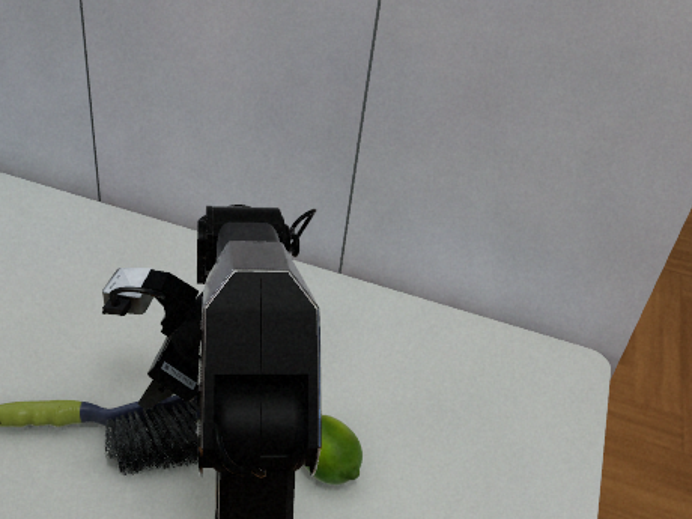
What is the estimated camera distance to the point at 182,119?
109.2 cm

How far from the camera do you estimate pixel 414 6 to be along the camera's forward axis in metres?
0.91

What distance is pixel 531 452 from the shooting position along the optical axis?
0.94 metres

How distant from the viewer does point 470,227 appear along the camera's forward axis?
3.452 ft

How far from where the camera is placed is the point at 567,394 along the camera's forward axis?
40.28 inches

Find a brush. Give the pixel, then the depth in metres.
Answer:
(128, 440), 0.863 metres

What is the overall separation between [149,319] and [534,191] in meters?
0.51

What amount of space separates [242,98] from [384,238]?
0.27 meters

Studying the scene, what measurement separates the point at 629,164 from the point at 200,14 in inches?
21.40

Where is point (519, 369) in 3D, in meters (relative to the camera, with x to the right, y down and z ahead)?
(0.220, 0.141, 1.048)

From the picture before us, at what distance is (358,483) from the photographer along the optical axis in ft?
2.88

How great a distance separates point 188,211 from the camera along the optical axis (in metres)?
1.19

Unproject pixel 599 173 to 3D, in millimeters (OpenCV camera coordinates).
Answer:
(291, -100, 955)

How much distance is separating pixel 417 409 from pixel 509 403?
0.383ft

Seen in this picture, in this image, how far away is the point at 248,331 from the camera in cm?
51.0
